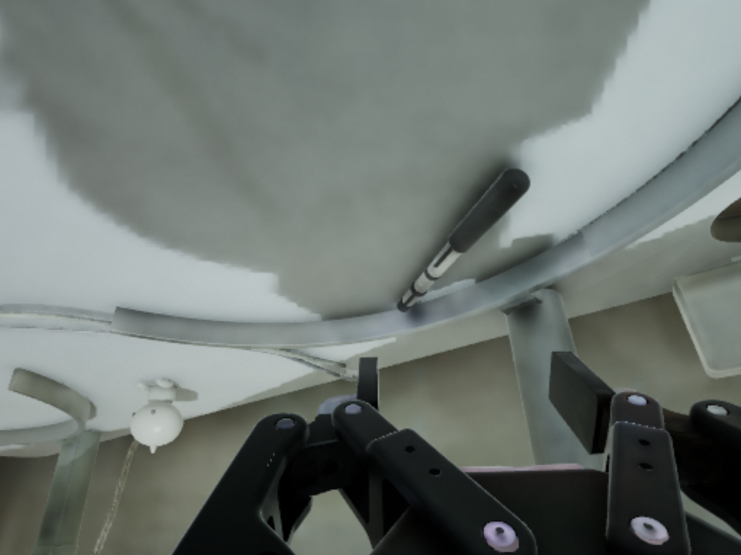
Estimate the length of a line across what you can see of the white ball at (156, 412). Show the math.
Actual span ≈ 6.9 cm
Edge pixels: (156, 379), (156, 448)
Apparent span = 448 - 379 = 69 px
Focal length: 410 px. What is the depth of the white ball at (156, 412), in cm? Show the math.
Depth = focal length · actual span / apparent span = 410 · 6.9 / 69 = 41.0 cm
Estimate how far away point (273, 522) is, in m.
0.093
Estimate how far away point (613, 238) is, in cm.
21.4
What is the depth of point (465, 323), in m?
0.342
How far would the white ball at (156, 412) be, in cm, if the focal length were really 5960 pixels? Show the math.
Depth = focal length · actual span / apparent span = 5960 · 6.9 / 69 = 596.0 cm
